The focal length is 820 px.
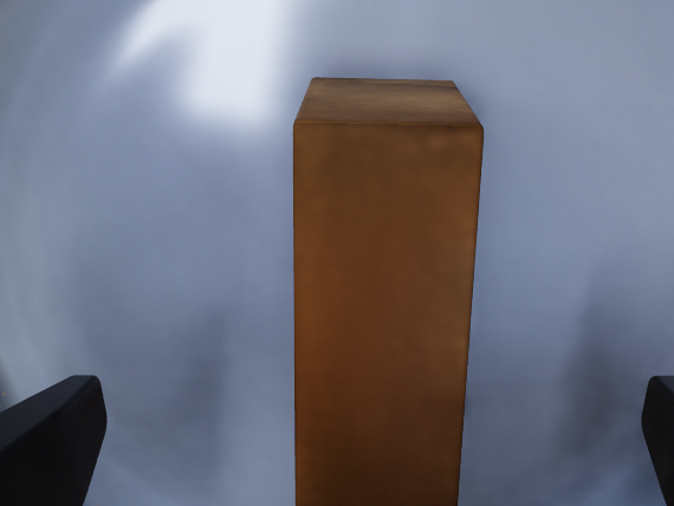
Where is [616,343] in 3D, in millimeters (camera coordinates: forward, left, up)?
(214, -74, -24)

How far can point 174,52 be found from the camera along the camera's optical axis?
19.1cm

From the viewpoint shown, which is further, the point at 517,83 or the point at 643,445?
the point at 643,445

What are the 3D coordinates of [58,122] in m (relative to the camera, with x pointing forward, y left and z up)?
(0.197, 0.066, 0.031)

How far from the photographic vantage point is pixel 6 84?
19.2 centimetres

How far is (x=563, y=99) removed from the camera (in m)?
0.192

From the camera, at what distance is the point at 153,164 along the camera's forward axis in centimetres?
20.1

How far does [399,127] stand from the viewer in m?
0.143

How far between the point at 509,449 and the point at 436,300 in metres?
0.091

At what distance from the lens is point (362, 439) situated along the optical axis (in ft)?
0.541

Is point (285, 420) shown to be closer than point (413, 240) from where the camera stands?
No

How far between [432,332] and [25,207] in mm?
110

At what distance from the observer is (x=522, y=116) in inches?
7.63

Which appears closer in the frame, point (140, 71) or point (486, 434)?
point (140, 71)

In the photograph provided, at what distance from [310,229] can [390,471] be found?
2.13 inches

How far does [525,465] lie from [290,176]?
0.105m

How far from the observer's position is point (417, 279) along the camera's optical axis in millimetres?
152

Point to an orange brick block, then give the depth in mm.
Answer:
[407, 391], 161 mm
